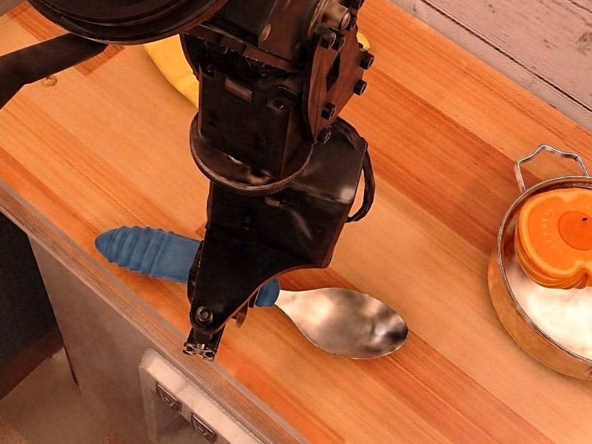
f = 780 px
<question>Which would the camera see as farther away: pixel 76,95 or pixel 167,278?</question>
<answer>pixel 76,95</answer>
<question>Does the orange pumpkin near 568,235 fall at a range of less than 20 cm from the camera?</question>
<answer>No</answer>
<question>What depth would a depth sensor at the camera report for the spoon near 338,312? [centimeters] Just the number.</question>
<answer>34.0</answer>
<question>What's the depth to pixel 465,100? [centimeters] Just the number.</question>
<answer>43.7</answer>
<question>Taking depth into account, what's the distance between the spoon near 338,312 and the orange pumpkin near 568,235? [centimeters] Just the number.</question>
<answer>11.4</answer>
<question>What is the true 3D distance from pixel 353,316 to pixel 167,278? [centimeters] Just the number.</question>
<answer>8.2</answer>
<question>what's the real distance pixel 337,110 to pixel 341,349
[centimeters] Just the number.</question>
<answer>12.7</answer>
